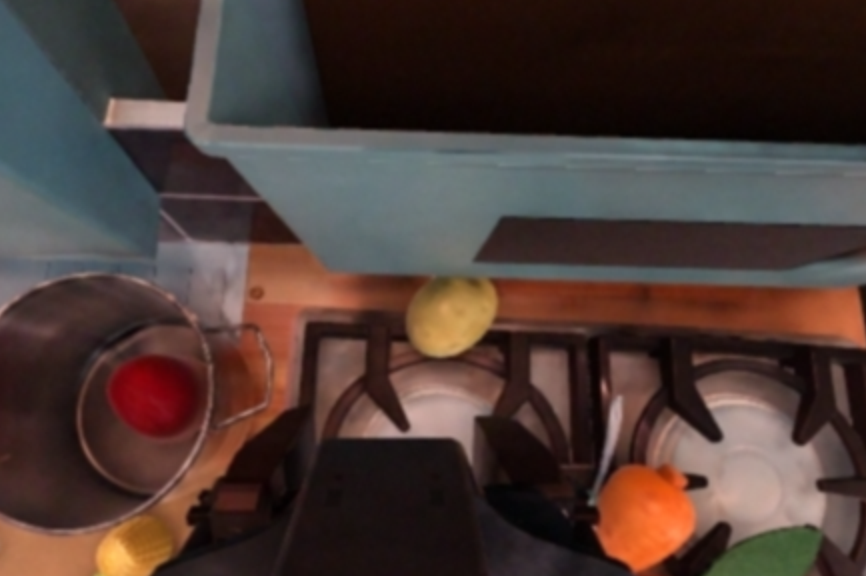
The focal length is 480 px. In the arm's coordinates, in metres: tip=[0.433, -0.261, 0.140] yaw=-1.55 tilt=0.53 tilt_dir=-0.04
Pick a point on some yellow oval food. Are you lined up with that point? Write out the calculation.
Yellow oval food: pixel (459, 321)
Spot straight below the gripper: (396, 432)
Gap right in the picture ~ 0.024 m
Gap up in the picture ~ 0.045 m
Picture right, in the arm's axes = (cos(yaw), sin(yaw)) = (cos(-1.55), sin(-1.55)) = (0.021, -1.000)
Picture up, in the arm's axes = (-sin(yaw), cos(yaw)) = (1.000, 0.021)
Move = gap right * picture right + gap up * picture up = 0.024 * (0.021, -1.000) + 0.045 * (1.000, 0.021) = (0.046, -0.023) m
New position = tip + move = (0.433, -0.261) + (0.046, -0.023) = (0.479, -0.284) m
Distance to move = sqrt(0.046**2 + (-0.023)**2) = 0.051 m
Lined up (within 0.02 m)? 0.051 >= 0.02, so no
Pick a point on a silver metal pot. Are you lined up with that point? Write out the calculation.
Silver metal pot: pixel (53, 419)
Spot straight below the gripper: (396, 432)
Gap right in the picture ~ -0.156 m
Gap up in the picture ~ 0.006 m
Picture right, in the arm's axes = (cos(yaw), sin(yaw)) = (cos(-1.55), sin(-1.55)) = (0.021, -1.000)
Picture up, in the arm's axes = (-sin(yaw), cos(yaw)) = (1.000, 0.021)
Move = gap right * picture right + gap up * picture up = -0.156 * (0.021, -1.000) + 0.006 * (1.000, 0.021) = (0.003, 0.156) m
New position = tip + move = (0.433, -0.261) + (0.003, 0.156) = (0.436, -0.105) m
Distance to move = sqrt(0.003**2 + 0.156**2) = 0.156 m
Lined up (within 0.02 m)? 0.156 >= 0.02, so no
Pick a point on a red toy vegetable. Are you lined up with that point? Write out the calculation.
Red toy vegetable: pixel (167, 401)
Spot straight below the gripper: (396, 432)
Gap right in the picture ~ -0.095 m
Gap up in the picture ~ 0.013 m
Picture right, in the arm's axes = (cos(yaw), sin(yaw)) = (cos(-1.55), sin(-1.55)) = (0.021, -1.000)
Picture up, in the arm's axes = (-sin(yaw), cos(yaw)) = (1.000, 0.021)
Move = gap right * picture right + gap up * picture up = -0.095 * (0.021, -1.000) + 0.013 * (1.000, 0.021) = (0.011, 0.095) m
New position = tip + move = (0.433, -0.261) + (0.011, 0.095) = (0.444, -0.166) m
Distance to move = sqrt(0.011**2 + 0.095**2) = 0.096 m
Lined up (within 0.02 m)? 0.096 >= 0.02, so no
